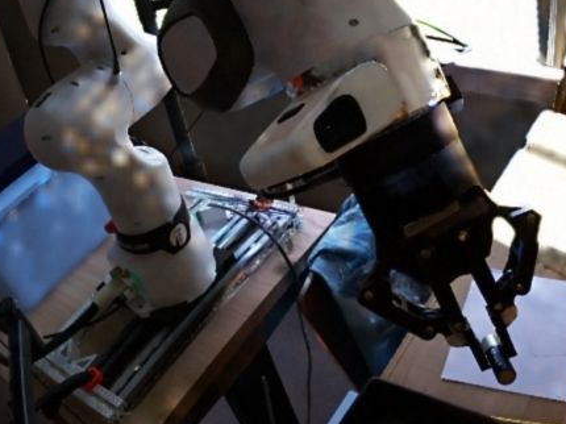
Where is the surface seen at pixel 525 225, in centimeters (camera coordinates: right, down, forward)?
(14.9, 0.6, 30.7)

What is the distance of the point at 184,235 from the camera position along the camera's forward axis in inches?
32.03

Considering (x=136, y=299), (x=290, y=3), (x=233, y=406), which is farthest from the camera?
(x=233, y=406)

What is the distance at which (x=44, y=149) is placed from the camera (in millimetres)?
618

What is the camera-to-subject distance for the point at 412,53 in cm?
27.7

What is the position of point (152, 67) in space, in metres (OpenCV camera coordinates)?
(-0.184, -0.197, 0.710)

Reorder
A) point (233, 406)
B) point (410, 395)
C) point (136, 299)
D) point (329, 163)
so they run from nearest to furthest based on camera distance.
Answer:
point (329, 163) < point (410, 395) < point (136, 299) < point (233, 406)

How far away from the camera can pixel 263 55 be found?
311mm

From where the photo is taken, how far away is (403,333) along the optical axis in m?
0.803

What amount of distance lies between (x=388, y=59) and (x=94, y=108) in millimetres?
467

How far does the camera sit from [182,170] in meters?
1.287

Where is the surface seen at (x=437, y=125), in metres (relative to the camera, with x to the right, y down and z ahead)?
(0.084, -0.050, 0.289)

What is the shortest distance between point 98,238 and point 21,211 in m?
0.212

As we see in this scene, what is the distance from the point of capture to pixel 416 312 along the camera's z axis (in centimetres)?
35.5

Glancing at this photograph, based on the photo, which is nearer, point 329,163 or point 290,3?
point 290,3

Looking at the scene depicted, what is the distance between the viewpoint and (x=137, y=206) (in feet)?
2.453

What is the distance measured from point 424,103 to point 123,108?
49.4cm

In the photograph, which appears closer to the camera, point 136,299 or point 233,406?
point 136,299

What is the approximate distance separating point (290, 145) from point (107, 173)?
504 mm

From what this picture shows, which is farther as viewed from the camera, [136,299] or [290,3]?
[136,299]

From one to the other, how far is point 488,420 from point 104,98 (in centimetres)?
59.2

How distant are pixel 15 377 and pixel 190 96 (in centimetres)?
35.7

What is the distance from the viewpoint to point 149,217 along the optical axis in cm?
76.4
